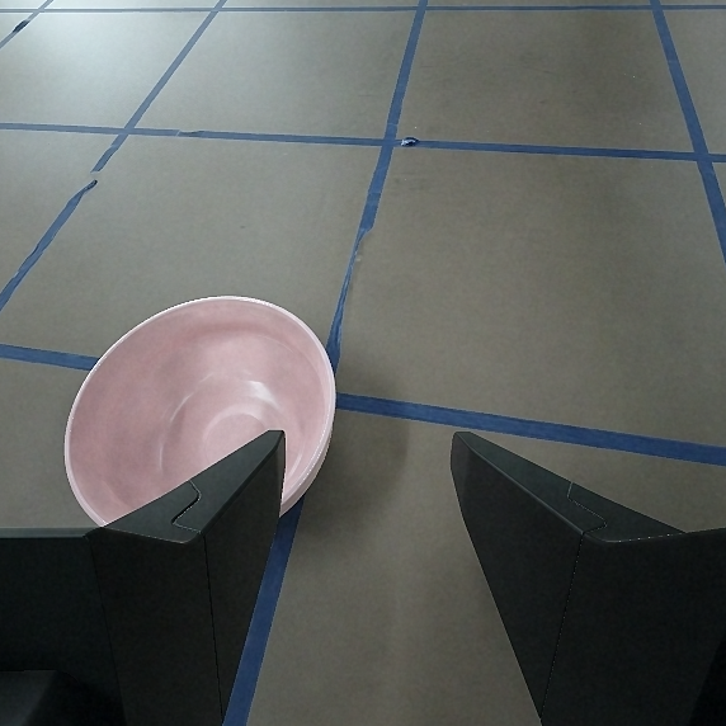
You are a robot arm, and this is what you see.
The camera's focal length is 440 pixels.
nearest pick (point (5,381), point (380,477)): point (380,477)
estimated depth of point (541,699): 0.073 meters
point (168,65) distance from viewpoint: 0.460 meters
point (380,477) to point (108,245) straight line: 0.271 meters
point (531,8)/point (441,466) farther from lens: point (531,8)
